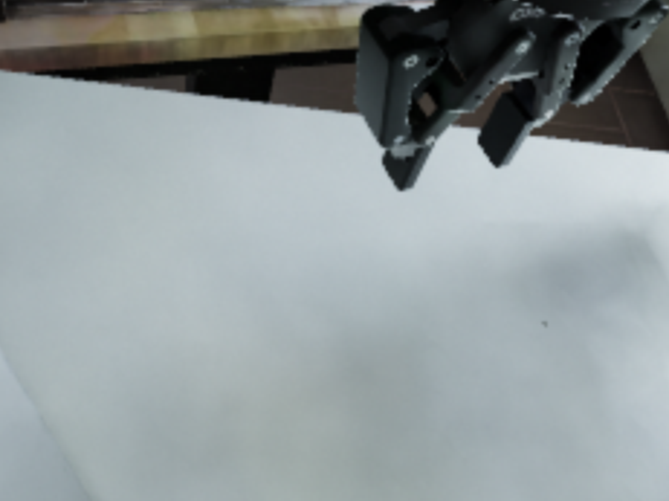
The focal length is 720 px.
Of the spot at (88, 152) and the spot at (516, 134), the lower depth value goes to the spot at (516, 134).
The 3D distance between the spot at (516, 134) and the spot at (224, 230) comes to 241 mm.
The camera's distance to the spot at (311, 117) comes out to 607 mm.
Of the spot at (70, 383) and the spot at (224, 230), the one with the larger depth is the spot at (224, 230).
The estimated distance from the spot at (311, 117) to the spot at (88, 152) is 187 mm.
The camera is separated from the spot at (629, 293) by 569 mm.
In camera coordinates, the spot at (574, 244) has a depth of 586 mm.
